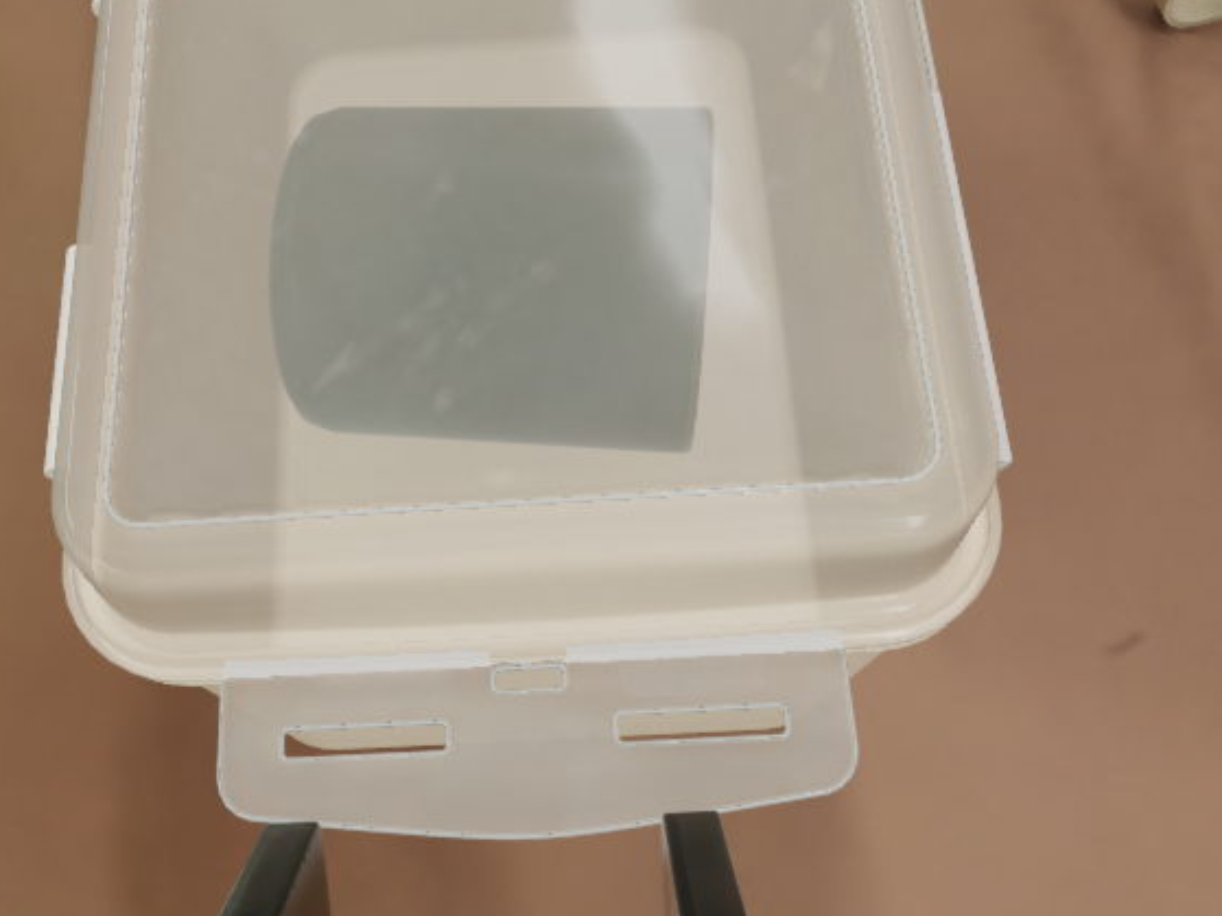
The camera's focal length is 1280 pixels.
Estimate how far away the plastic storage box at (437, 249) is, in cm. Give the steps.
Real span ≈ 13.7 cm
Opposite edges: (67, 249), (970, 249)
Span in pixels = 970 − 67 = 903 px
Depth = focal length × real span ÷ span in pixels = 1280 × 13.7 ÷ 903 = 19.4 cm
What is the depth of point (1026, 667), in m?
0.299
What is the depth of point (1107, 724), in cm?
29.3
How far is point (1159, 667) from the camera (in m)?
0.297
